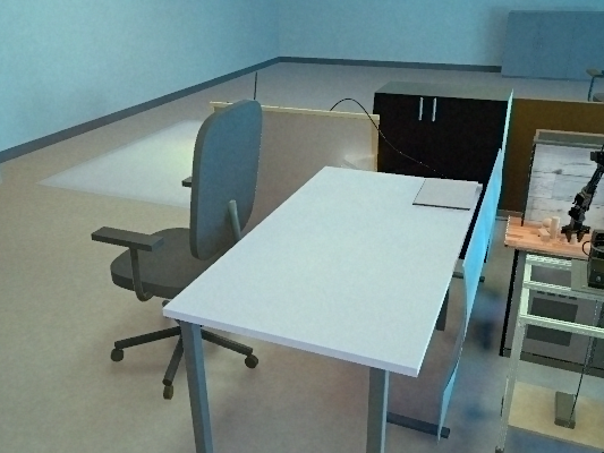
what is distance between the point at (450, 408) and the point at (147, 279)
I need it in m. Leave out the unit. Answer: 1.25
Check: the point at (435, 202) nearer than 1 metre to camera? Answer: No
what depth is the point at (451, 421) at
I need it in m. Leave out the unit. Answer: 2.12
